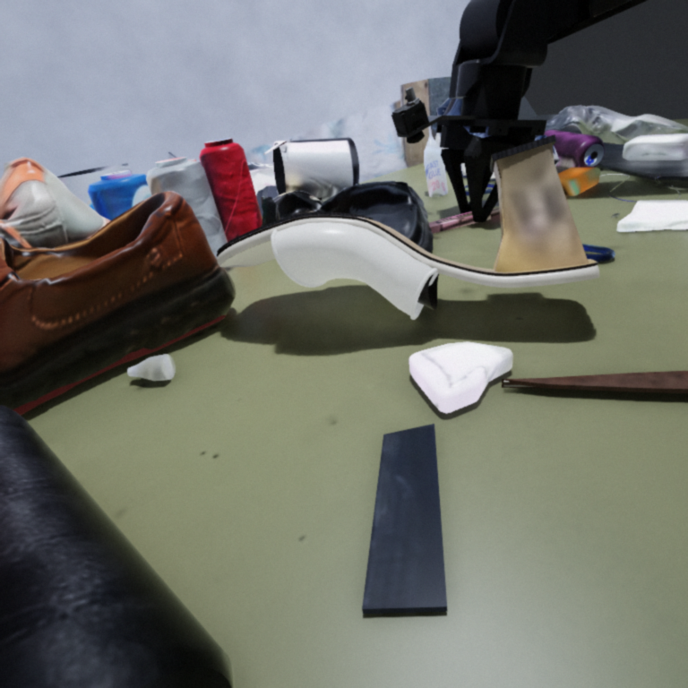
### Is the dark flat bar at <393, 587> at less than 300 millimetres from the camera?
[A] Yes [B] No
[A]

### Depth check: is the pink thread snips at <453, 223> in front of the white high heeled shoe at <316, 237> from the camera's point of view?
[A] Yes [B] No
[B]

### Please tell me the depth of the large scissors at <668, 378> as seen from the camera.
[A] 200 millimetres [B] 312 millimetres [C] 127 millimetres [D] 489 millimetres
[A]

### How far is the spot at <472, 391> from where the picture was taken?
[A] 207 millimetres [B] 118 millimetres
[A]

